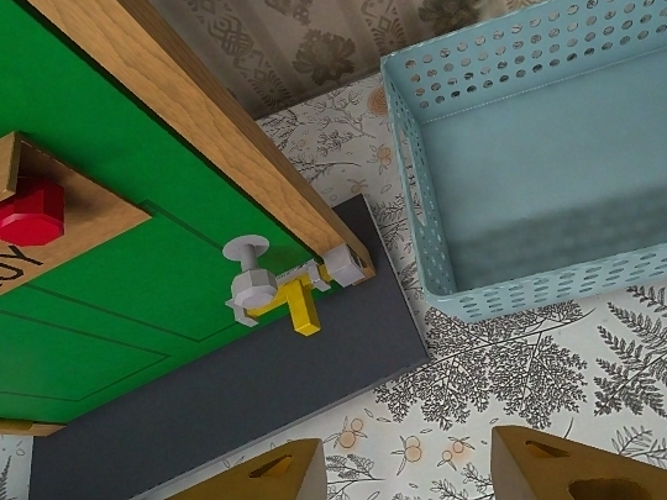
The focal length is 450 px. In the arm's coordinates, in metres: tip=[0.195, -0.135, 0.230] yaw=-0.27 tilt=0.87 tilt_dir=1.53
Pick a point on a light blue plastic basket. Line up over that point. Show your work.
Light blue plastic basket: pixel (535, 187)
Spot straight below the gripper: (506, 456)
Error right in the picture: about 0.055 m
Error up in the picture: about 0.184 m
Picture right, in the arm's axes = (cos(yaw), sin(yaw)) = (cos(-0.27), sin(-0.27)) = (0.964, -0.267)
Picture up, in the arm's axes = (-sin(yaw), cos(yaw)) = (0.267, 0.964)
Move = error right * picture right + error up * picture up = 0.055 * (0.964, -0.267) + 0.184 * (0.267, 0.964) = (0.102, 0.163) m
Target = tip + move = (0.195, -0.135) + (0.102, 0.163) = (0.297, 0.028) m
Distance to move = sqrt(0.102^2 + 0.163^2) = 0.192 m
Already lined up (within 0.02 m)? 0.192 >= 0.02, so no
